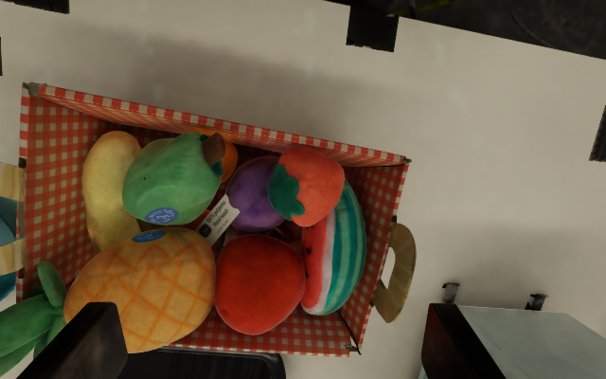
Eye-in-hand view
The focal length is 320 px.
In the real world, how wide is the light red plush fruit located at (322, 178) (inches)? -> Looks like 2.0 inches.
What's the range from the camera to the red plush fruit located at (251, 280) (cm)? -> The red plush fruit located at (251, 280) sits about 23.5 centimetres away.
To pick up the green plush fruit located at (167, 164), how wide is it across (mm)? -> 66 millimetres, roughly.
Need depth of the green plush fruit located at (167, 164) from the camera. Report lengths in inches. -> Depth: 7.9 inches.
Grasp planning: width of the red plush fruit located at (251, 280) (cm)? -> It measures about 7.2 centimetres.
